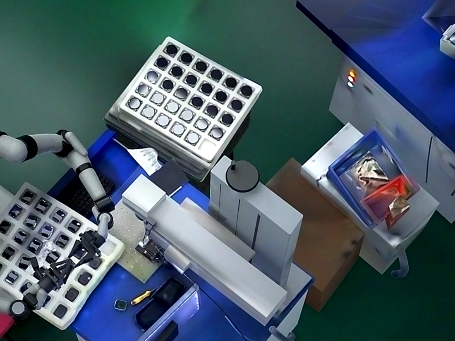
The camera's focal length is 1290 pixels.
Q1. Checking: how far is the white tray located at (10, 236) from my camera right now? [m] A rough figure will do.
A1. 4.9 m

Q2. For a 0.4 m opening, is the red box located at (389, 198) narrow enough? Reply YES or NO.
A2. YES

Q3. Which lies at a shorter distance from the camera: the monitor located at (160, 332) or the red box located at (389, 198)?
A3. the monitor

